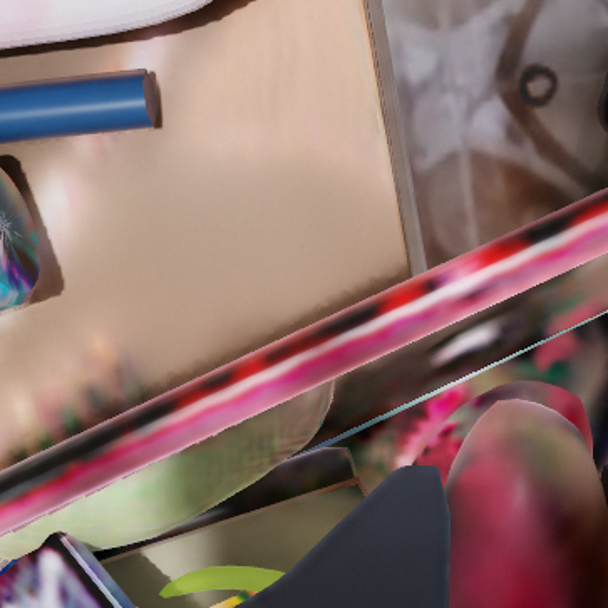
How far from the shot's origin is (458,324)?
154 mm

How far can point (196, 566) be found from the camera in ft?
0.518

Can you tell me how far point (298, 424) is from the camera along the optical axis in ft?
0.465

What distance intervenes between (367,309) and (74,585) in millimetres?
64

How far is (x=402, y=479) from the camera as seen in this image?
0.246 ft

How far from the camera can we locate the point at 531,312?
0.157 m

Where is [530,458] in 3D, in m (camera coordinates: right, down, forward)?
(0.015, 0.010, 0.077)

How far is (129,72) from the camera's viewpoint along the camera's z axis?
0.156m

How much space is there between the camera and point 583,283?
155mm

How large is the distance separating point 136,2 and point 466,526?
0.090 metres

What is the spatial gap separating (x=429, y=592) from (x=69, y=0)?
114 mm

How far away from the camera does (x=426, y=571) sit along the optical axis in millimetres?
51

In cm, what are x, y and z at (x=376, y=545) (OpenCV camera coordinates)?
(0.3, 1.1, 5.6)
